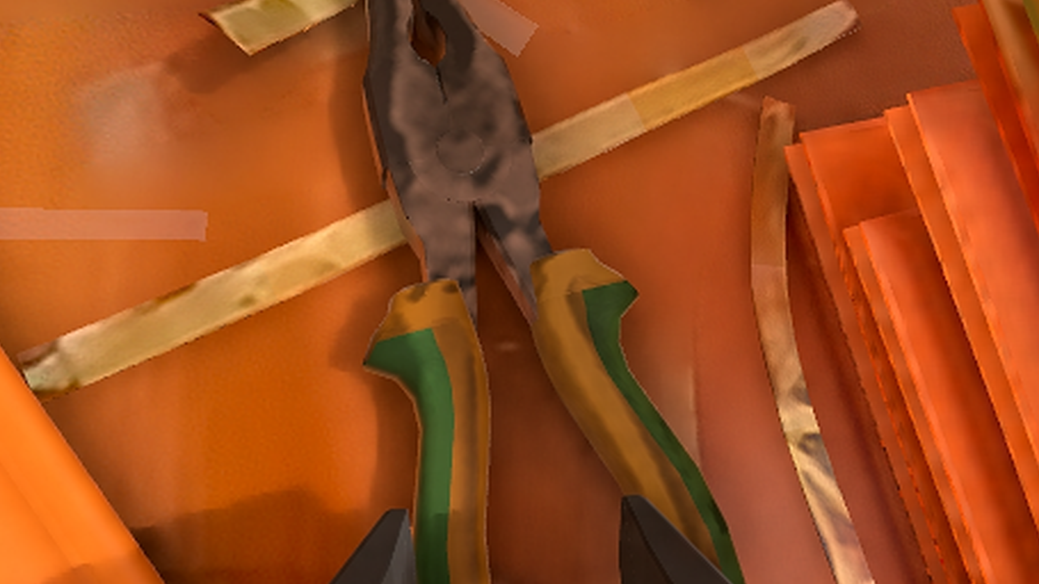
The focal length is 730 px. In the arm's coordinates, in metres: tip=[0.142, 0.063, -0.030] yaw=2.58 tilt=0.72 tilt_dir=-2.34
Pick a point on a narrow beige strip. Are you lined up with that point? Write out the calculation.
Narrow beige strip: pixel (841, 544)
Spot straight below the gripper: (489, 521)
Offset right in the image ≈ 0.070 m
Offset up in the image ≈ -0.008 m
Image right, in the arm's axes = (cos(yaw), sin(yaw)) = (cos(2.58), sin(2.58)) = (-0.846, 0.533)
Image up, in the arm's axes = (-sin(yaw), cos(yaw)) = (-0.533, -0.846)
Move = offset right * image right + offset up * image up = 0.070 * (-0.846, 0.533) + (-0.008) * (-0.533, -0.846) = (-0.055, 0.044) m
Goal = tip + move = (0.142, 0.063) + (-0.055, 0.044) = (0.087, 0.107) m
Length of the move = sqrt((-0.055)^2 + 0.044^2) = 0.070 m
Lined up (within 0.02 m)? 0.070 >= 0.02, so no
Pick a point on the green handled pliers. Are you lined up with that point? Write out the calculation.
Green handled pliers: pixel (453, 131)
Spot straight below the gripper: (489, 521)
Offset right in the image ≈ -0.006 m
Offset up in the image ≈ 0.071 m
Image right, in the arm's axes = (cos(yaw), sin(yaw)) = (cos(2.58), sin(2.58)) = (-0.846, 0.533)
Image up, in the arm's axes = (-sin(yaw), cos(yaw)) = (-0.533, -0.846)
Move = offset right * image right + offset up * image up = -0.006 * (-0.846, 0.533) + 0.071 * (-0.533, -0.846) = (-0.033, -0.063) m
Goal = tip + move = (0.142, 0.063) + (-0.033, -0.063) = (0.109, 0.000) m
Length of the move = sqrt((-0.033)^2 + (-0.063)^2) = 0.071 m
Lined up (within 0.02 m)? 0.071 >= 0.02, so no
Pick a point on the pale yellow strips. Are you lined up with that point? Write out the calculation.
Pale yellow strips: pixel (293, 3)
Spot straight below the gripper: (489, 521)
Offset right in the image ≈ -0.033 m
Offset up in the image ≈ 0.096 m
Image right, in the arm's axes = (cos(yaw), sin(yaw)) = (cos(2.58), sin(2.58)) = (-0.846, 0.533)
Image up, in the arm's axes = (-sin(yaw), cos(yaw)) = (-0.533, -0.846)
Move = offset right * image right + offset up * image up = -0.033 * (-0.846, 0.533) + 0.096 * (-0.533, -0.846) = (-0.023, -0.099) m
Goal = tip + move = (0.142, 0.063) + (-0.023, -0.099) = (0.119, -0.036) m
Length of the move = sqrt((-0.023)^2 + (-0.099)^2) = 0.102 m
Lined up (within 0.02 m)? 0.102 >= 0.02, so no
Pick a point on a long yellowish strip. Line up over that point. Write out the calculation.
Long yellowish strip: pixel (87, 361)
Spot straight below the gripper: (489, 521)
Offset right in the image ≈ -0.067 m
Offset up in the image ≈ 0.032 m
Image right, in the arm's axes = (cos(yaw), sin(yaw)) = (cos(2.58), sin(2.58)) = (-0.846, 0.533)
Image up, in the arm's axes = (-sin(yaw), cos(yaw)) = (-0.533, -0.846)
Move = offset right * image right + offset up * image up = -0.067 * (-0.846, 0.533) + 0.032 * (-0.533, -0.846) = (0.040, -0.063) m
Goal = tip + move = (0.142, 0.063) + (0.040, -0.063) = (0.182, 0.000) m
Length of the move = sqrt(0.040^2 + (-0.063)^2) = 0.075 m
Already lined up (within 0.02 m)? 0.075 >= 0.02, so no
